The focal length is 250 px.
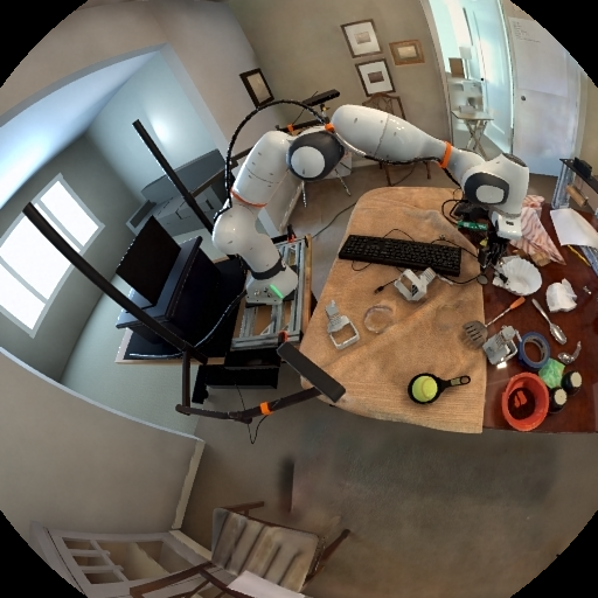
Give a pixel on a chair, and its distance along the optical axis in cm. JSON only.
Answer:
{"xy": [273, 554], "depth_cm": 62.0}

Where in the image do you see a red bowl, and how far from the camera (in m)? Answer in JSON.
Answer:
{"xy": [529, 390], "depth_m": 0.427}

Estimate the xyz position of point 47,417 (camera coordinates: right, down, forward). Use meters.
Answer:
(-1.092, 0.514, 0.609)

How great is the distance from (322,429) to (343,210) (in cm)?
201.0

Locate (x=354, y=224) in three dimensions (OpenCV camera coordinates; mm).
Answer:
(237, -317, 1029)

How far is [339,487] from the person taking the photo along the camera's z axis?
1084 mm

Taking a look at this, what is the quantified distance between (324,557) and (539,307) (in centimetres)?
152.5

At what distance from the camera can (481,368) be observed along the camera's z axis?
1.743 ft

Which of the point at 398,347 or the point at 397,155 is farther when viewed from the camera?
the point at 398,347

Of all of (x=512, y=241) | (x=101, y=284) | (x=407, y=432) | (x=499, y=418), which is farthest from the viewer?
(x=407, y=432)

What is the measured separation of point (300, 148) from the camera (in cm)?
42.9

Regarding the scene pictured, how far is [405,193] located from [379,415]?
972 millimetres

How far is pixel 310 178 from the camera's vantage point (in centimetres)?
47.3

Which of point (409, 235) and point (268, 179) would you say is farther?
point (409, 235)

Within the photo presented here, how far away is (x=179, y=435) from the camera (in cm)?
131.6

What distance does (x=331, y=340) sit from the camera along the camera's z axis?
75.7cm

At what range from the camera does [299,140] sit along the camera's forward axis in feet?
1.399

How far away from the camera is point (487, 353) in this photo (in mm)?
527

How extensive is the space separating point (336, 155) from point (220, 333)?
81.0 centimetres

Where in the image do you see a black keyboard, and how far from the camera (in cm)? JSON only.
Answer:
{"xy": [390, 256], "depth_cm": 83.9}
